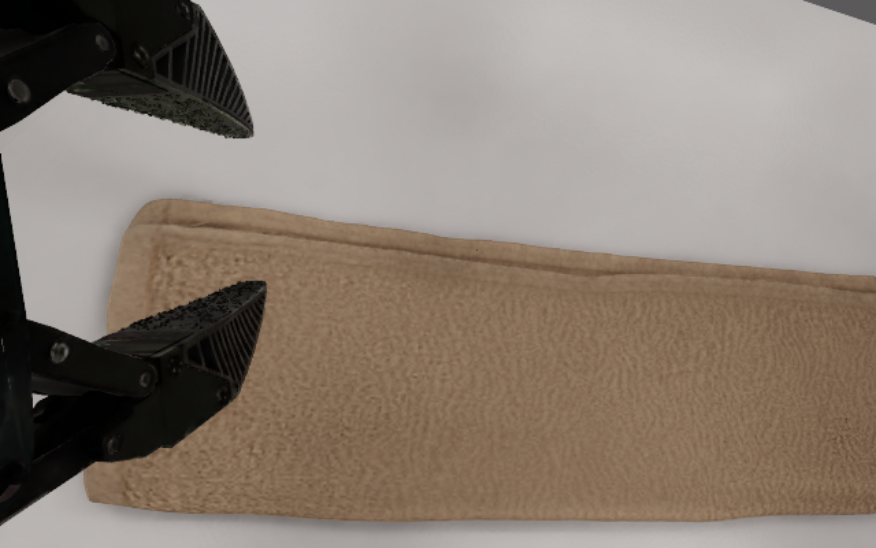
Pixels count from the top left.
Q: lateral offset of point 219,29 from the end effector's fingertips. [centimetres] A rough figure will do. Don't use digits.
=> seven centimetres left
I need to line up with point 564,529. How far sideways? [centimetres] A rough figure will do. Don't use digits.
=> fourteen centimetres right
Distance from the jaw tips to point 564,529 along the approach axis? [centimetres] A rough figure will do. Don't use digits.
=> ten centimetres
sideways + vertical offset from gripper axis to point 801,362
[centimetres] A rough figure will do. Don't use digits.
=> thirty-one centimetres right; eleven centimetres down
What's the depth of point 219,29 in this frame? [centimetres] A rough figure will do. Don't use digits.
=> thirty centimetres
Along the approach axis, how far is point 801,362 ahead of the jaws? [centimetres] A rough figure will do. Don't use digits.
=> sixteen centimetres
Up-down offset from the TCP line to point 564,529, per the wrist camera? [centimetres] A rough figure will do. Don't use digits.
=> twenty centimetres down
